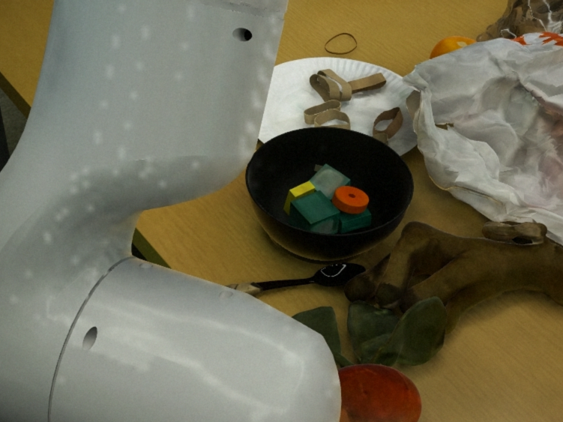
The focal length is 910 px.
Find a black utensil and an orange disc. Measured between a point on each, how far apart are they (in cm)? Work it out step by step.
Black utensil: pixel (338, 274), depth ≈ 91.2 cm
Orange disc: pixel (351, 202), depth ≈ 93.6 cm
Difference across the image ≈ 7.5 cm
Depth difference = 93.6 - 91.2 = 2.4 cm
Distance = √(difference across the image² + depth difference²) = √(7.5² + 2.4²) = 7.9 cm
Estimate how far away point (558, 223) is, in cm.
92.3
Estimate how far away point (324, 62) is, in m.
1.181
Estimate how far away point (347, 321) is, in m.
0.847
